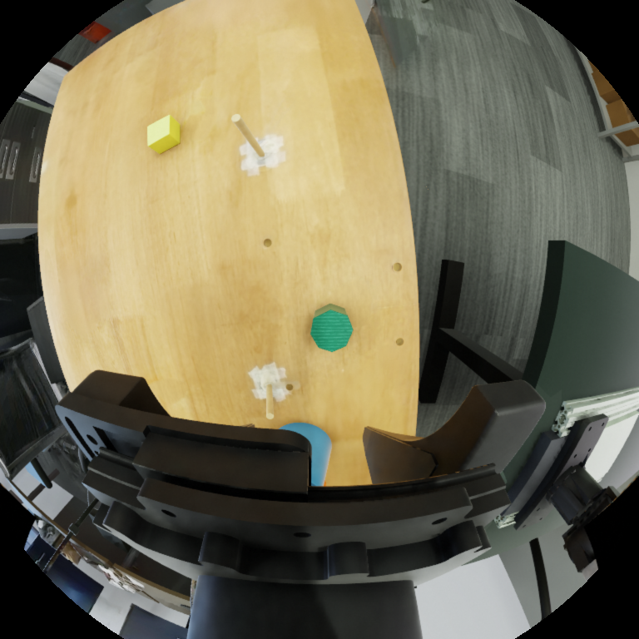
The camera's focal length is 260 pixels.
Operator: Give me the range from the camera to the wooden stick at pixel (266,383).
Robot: 11.0 in
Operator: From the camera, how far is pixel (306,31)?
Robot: 7.1 in
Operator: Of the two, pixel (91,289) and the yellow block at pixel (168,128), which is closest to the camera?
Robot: The yellow block at pixel (168,128)
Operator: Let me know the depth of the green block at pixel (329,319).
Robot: 9.0 in
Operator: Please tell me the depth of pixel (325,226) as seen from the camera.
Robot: 9.6 in
